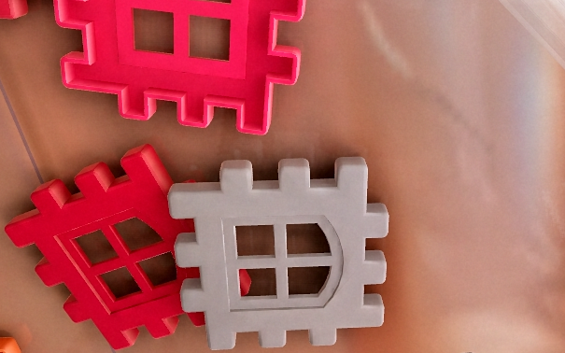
Prompt: Give an estimate of the distance between the surface at (477,346) and the surface at (19,217).
a. 13.4 cm
b. 7.4 cm
Response: a

Prompt: Give me the depth of the surface at (477,346).
a. 40.9 cm
b. 25.8 cm
c. 16.3 cm
Response: c

Prompt: Tell me how far into the scene the surface at (509,127) sits, measured from the camera.
a. 21.2 cm
b. 34.0 cm
c. 13.2 cm
Response: c

